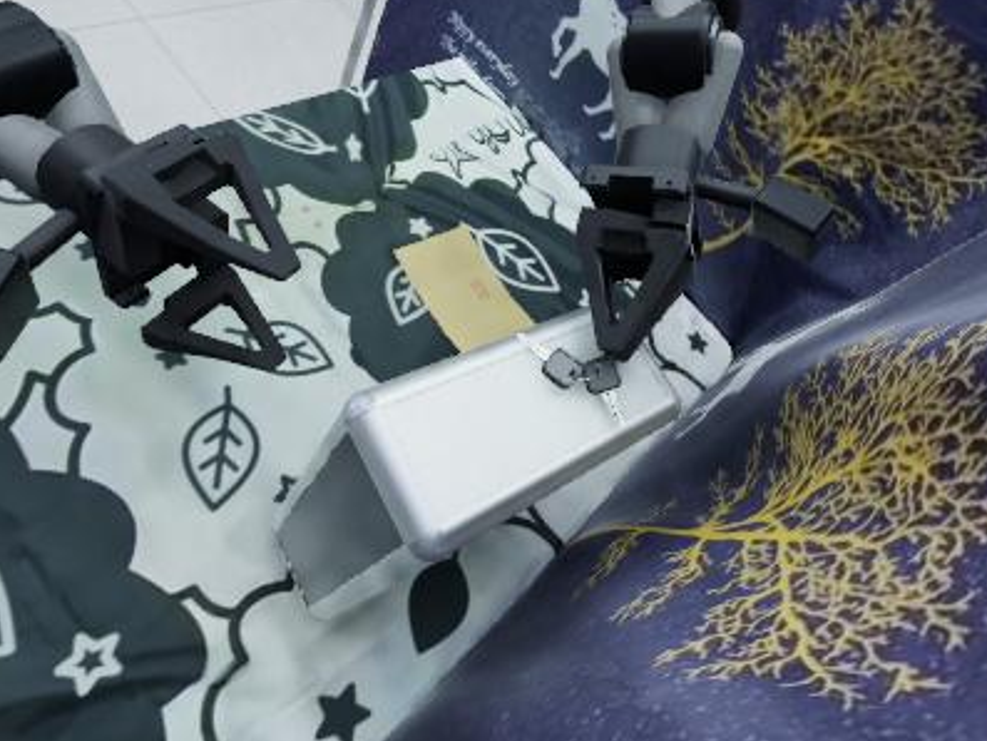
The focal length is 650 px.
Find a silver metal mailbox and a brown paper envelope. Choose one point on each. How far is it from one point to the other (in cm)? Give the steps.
Silver metal mailbox: pixel (416, 428), depth ≈ 34.0 cm
Brown paper envelope: pixel (471, 317), depth ≈ 74.6 cm
Gap in the image plane ≈ 6.3 cm
Depth gap = 74.6 - 34.0 = 40.6 cm
Distance = √(gap in the image plane² + depth gap²) = √(6.3² + 40.6²) = 41.1 cm
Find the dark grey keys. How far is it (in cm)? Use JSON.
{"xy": [565, 381], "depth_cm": 38.7}
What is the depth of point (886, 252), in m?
0.708
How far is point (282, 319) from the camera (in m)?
0.646
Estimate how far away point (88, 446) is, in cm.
52.1
